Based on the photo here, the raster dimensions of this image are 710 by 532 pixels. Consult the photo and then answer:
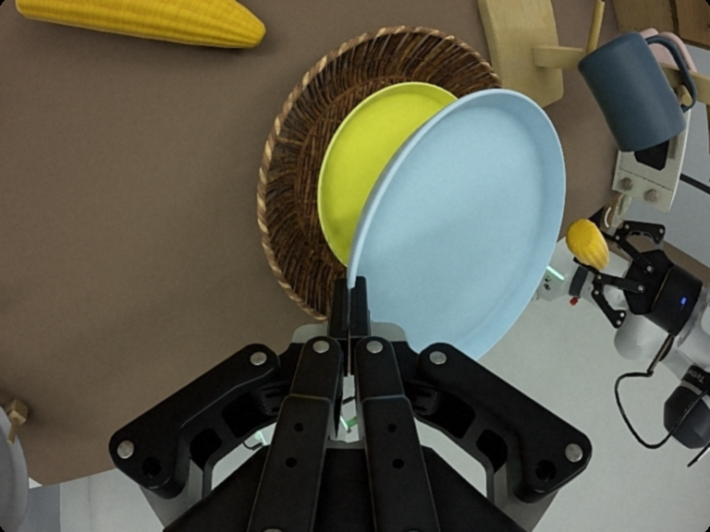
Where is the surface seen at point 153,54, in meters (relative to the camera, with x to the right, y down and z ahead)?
(-0.135, -0.142, 0.137)

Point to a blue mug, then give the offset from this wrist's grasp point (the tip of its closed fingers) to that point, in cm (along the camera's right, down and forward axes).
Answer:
(660, 115), offset (25.2, -13.6, 0.1)

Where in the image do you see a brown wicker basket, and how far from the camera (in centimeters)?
(307, 152), 22.1 centimeters

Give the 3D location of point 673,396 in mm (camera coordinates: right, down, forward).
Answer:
(415, 171, 209)

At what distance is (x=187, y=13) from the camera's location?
4.26 inches

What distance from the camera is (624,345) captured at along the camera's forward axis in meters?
0.48

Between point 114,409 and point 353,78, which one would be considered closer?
point 353,78

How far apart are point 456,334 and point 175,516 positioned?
20.3cm

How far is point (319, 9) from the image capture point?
17.2cm

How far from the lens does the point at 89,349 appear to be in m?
0.20

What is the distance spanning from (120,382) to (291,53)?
34.1 centimetres

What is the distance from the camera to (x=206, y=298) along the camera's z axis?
243mm

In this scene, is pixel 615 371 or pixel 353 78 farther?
pixel 615 371

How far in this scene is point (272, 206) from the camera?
20.4cm

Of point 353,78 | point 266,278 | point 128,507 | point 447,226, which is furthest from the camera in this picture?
point 128,507

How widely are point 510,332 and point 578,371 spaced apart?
1.645 feet

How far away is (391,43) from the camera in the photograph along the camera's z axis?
0.18 meters

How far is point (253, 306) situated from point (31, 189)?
8.80 inches

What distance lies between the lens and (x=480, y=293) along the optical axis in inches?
8.01
